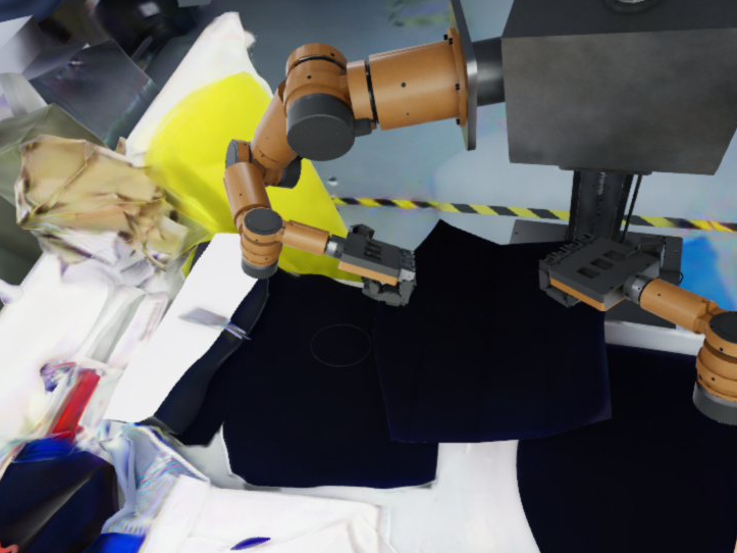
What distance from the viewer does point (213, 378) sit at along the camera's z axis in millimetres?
1276

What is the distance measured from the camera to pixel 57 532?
1005mm

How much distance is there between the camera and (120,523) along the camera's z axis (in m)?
1.02

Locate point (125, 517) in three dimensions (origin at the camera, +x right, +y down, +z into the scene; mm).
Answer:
(-527, 523, 1029)

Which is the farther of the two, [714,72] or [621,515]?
[621,515]

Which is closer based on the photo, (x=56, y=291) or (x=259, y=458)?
(x=259, y=458)

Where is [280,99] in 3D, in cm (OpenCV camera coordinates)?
(-17.4, -35.1, 93.1)

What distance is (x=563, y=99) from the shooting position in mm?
737

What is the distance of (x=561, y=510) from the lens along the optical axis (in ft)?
2.90

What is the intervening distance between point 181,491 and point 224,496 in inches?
3.72

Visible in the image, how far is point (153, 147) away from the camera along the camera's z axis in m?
1.44

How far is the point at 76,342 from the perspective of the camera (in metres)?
1.33

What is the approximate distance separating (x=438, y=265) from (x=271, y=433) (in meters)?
0.57

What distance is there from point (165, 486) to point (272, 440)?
253 mm

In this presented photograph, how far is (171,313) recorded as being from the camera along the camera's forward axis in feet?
4.23

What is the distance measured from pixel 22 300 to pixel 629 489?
1554mm

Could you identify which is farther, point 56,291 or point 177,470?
point 56,291
